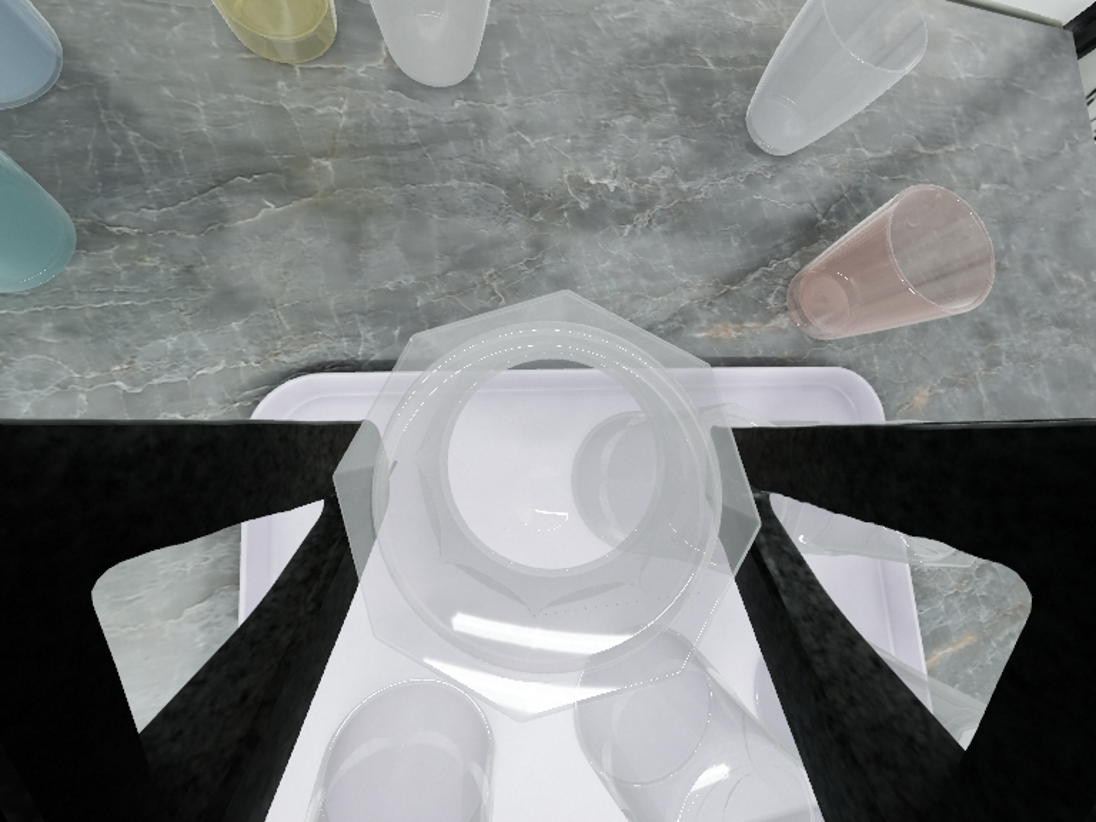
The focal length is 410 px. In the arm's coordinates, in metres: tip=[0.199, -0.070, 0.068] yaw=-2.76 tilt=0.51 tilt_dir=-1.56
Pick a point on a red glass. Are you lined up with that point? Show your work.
Red glass: pixel (862, 286)
Where the gripper would land: (494, 467)
Offset right in the image: about 0.199 m
Offset up in the image: about 0.102 m
Image right, in the arm's axes = (cos(yaw), sin(yaw)) = (cos(-2.76), sin(-2.76)) = (-0.928, -0.372)
Image up, in the arm's axes = (-sin(yaw), cos(yaw)) = (0.372, -0.928)
Move = offset right * image right + offset up * image up = 0.199 * (-0.928, -0.372) + 0.102 * (0.372, -0.928) = (-0.147, -0.169) m
Goal = tip + move = (0.199, -0.070) + (-0.147, -0.169) = (0.052, -0.239) m
Distance to move = sqrt((-0.147)^2 + (-0.169)^2) = 0.224 m
Lined up (within 0.02 m)? 0.224 >= 0.02, so no
